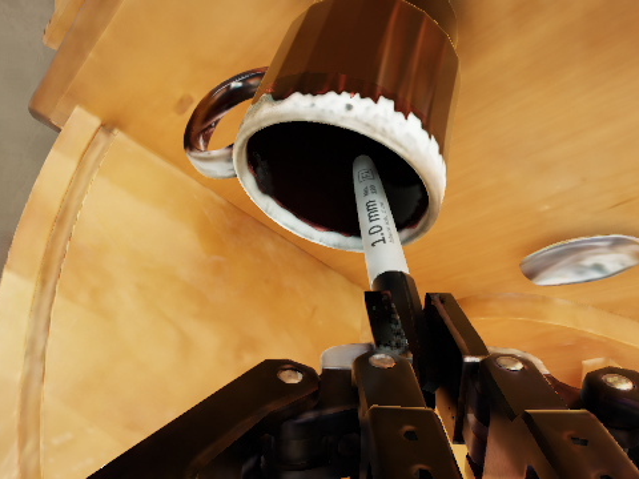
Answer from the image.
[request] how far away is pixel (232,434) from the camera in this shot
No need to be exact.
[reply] ~0.10 metres
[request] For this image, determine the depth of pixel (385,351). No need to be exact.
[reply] ~0.13 metres
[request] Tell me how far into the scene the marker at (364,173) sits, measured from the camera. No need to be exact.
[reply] ~0.24 metres
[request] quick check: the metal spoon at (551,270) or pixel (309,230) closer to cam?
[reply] pixel (309,230)
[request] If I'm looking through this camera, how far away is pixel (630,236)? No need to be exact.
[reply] ~0.33 metres
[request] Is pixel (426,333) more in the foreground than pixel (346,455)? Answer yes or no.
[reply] no
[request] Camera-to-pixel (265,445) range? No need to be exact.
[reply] ~0.12 metres
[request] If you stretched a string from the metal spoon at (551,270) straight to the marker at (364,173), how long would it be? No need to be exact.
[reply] ~0.17 metres
